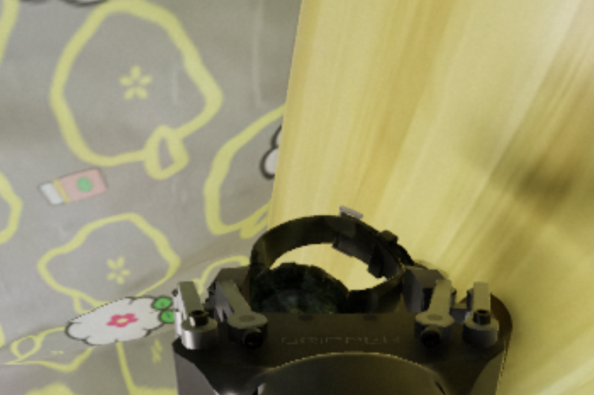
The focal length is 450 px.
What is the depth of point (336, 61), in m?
0.408
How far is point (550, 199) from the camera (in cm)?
24.7
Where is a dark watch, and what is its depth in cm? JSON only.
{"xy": [299, 283], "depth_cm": 17.8}
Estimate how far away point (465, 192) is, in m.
0.311
